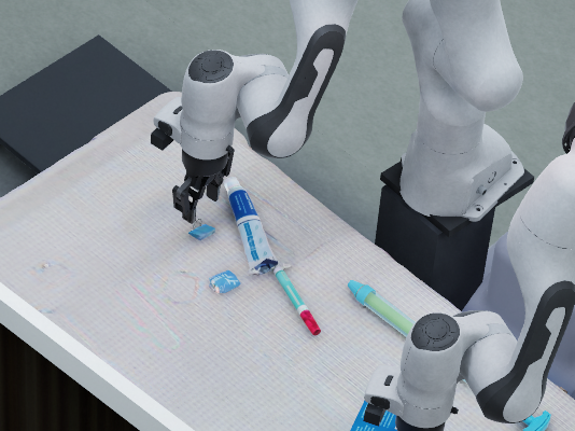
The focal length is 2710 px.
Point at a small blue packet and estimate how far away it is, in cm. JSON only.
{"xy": [227, 283], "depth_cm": 445.4}
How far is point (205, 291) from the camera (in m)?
4.452
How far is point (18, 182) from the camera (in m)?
5.571
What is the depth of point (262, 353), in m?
4.367
